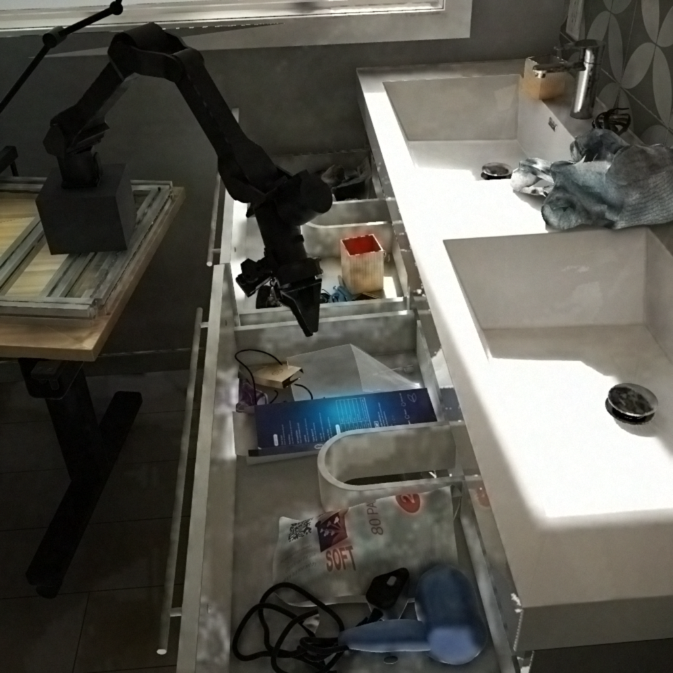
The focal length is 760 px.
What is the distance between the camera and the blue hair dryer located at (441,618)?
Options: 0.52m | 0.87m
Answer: 0.87m
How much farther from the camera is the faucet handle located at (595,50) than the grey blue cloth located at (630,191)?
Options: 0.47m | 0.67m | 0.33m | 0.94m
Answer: 0.33m
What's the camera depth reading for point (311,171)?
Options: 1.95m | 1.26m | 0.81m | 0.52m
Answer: 1.95m
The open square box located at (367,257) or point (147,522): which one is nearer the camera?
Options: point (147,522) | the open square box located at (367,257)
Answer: the open square box located at (367,257)
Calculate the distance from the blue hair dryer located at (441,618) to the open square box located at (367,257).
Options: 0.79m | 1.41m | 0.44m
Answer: 0.79m
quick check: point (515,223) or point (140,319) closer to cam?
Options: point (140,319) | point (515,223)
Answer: point (515,223)
